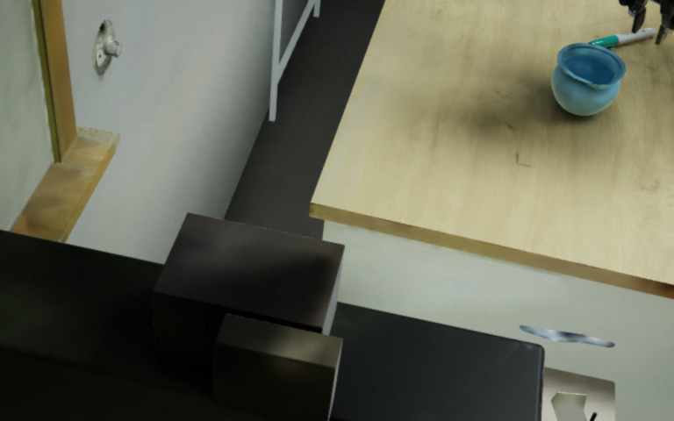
Q: distance camera the dark box at [257, 373]
A: 2.5 ft
Q: Does point [79, 380] appear deeper in the image than the marker at [629, 37]?
A: no
Q: How far back is point [315, 42] relative to the small blue pot at [576, 87], as seen by the camera?
A: 5.6 ft
